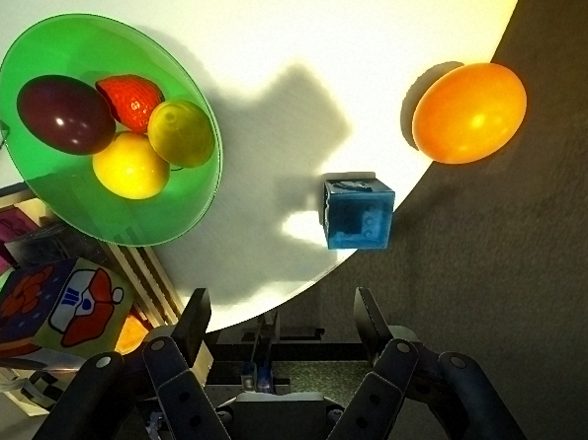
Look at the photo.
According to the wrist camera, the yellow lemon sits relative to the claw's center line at 4 inches up.
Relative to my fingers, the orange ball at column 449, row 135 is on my right.
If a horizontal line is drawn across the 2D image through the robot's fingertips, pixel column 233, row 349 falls below it.
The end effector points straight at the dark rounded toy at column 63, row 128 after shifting 6 inches to the left and 4 inches up.
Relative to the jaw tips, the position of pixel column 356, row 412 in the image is lower.
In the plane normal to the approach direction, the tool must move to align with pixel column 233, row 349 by 4 inches to the left and 12 inches down.
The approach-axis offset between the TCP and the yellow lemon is 3 inches.
